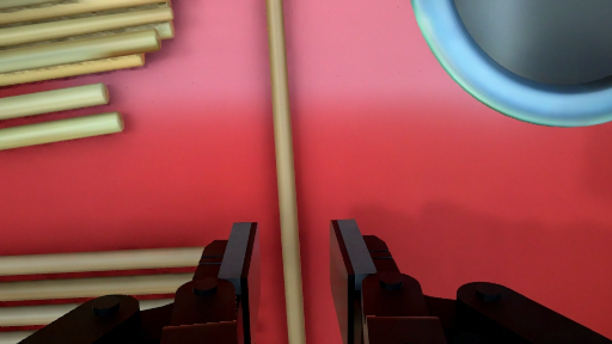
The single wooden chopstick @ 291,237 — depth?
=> around 8.2 in
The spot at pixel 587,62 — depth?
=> around 8.3 in
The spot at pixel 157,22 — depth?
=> around 7.4 in
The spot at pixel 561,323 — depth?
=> around 4.0 in
